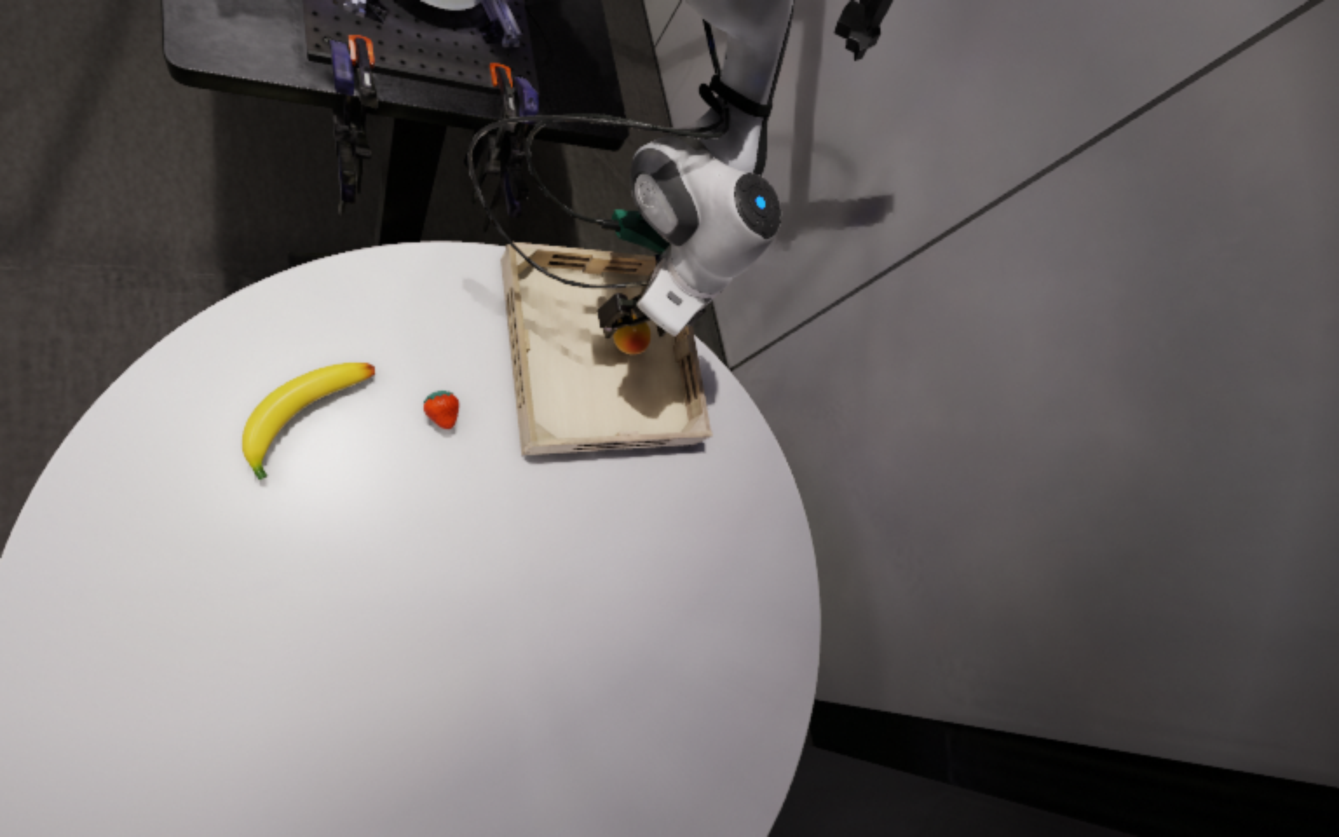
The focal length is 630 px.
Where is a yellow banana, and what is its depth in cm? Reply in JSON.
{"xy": [319, 387], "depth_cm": 74.9}
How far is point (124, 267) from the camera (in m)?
1.351
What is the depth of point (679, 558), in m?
0.935
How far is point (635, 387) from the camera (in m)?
0.976
